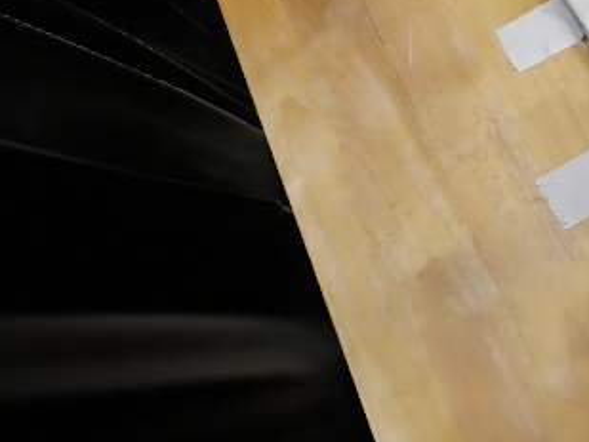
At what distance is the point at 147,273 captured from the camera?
1.673 feet

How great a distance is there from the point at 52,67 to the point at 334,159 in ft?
0.86

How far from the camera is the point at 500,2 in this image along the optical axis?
0.54m

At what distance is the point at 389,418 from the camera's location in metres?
0.53

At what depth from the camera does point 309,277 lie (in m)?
0.69

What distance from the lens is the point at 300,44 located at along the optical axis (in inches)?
25.65

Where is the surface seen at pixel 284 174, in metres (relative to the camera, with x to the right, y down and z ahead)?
(-0.008, -0.048, 0.632)

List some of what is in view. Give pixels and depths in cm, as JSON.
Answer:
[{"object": "duct tape", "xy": [580, 183], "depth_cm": 47.5}]

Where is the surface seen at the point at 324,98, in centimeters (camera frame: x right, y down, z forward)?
(3.2, -12.3, 62.3)

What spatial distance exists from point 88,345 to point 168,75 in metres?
0.34

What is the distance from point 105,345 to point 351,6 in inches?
15.86

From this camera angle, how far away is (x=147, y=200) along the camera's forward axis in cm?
47.4

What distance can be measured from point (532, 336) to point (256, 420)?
220 millimetres

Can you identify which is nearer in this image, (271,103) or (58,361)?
(58,361)

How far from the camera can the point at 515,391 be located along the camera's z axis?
18.79 inches

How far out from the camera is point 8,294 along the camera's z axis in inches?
16.68
